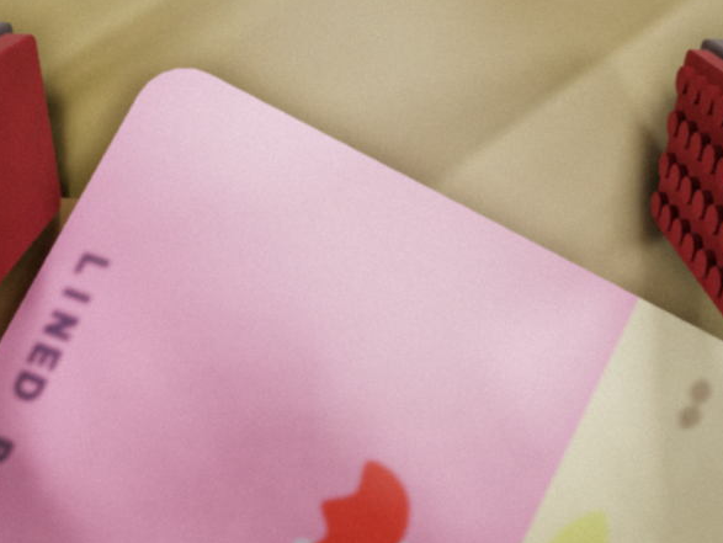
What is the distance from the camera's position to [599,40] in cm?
10.7

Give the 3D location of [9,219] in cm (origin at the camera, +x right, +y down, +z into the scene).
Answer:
(-3.7, -0.5, 8.8)

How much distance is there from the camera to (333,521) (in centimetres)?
9.9

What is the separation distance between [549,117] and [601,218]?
1.5 centimetres

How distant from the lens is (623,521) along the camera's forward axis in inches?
3.94

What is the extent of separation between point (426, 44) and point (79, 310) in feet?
0.180

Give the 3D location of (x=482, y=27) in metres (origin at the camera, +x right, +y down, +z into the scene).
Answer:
(0.016, -0.032, 0.107)

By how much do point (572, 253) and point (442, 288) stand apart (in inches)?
0.72

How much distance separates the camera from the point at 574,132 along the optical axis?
0.349 feet

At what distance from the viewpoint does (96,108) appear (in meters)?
0.106

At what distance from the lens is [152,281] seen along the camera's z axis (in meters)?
0.100

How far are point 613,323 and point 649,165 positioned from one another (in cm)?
2.1

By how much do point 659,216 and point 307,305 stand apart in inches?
1.73

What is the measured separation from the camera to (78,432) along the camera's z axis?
0.324 ft

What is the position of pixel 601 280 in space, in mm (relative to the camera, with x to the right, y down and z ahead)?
(30, 1, 102)

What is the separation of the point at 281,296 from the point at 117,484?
30mm

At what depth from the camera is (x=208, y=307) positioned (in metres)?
0.100

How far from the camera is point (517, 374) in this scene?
10.1 centimetres
